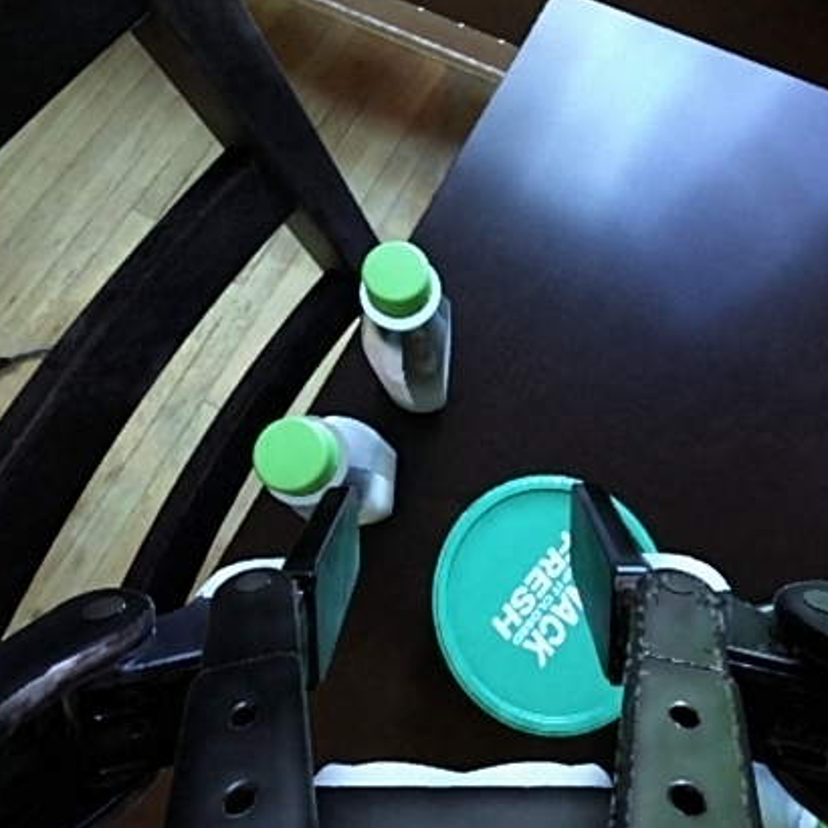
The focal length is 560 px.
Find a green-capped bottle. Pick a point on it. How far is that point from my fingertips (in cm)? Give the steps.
Where the fingertips would meet: at (464, 524), depth ≈ 13.2 cm
Green-capped bottle: at (396, 336), depth ≈ 23.9 cm
Ahead = object depth − fingertip depth = 23.9 − 13.2 = 10.7 cm
Right of the fingertips ≈ -2.9 cm
Down from the fingertips ≈ -4.3 cm
Total distance = √(ahead² + right² + down²) = √(10.7² + (-2.9)² + (-4.3)²) = 11.9 cm
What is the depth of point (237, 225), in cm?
29.9
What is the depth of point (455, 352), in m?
0.366
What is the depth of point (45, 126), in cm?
129.7
